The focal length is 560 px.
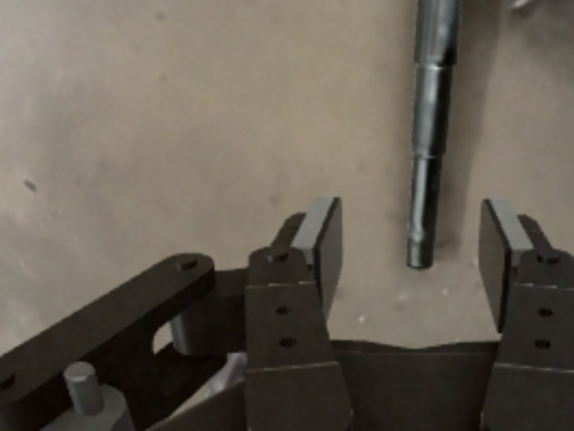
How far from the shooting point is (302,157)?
29.2cm

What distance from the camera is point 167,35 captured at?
0.937ft

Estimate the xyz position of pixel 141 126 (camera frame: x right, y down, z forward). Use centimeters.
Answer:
(-8.3, -4.8, 30.7)

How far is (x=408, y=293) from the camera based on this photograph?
0.307 m

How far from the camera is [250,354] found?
0.077 m

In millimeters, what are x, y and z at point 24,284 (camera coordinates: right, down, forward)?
(-188, 54, 372)

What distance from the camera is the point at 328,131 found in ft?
0.932

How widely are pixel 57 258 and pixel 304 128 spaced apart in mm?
193

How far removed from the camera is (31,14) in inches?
11.83

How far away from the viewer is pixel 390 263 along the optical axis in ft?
0.993

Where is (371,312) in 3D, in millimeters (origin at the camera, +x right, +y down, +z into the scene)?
(47, 56, 317)

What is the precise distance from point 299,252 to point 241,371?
0.217 meters

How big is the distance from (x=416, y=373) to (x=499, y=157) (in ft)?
0.710

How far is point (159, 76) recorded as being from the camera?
295mm

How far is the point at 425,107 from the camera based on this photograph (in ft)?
0.822

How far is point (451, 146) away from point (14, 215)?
284mm
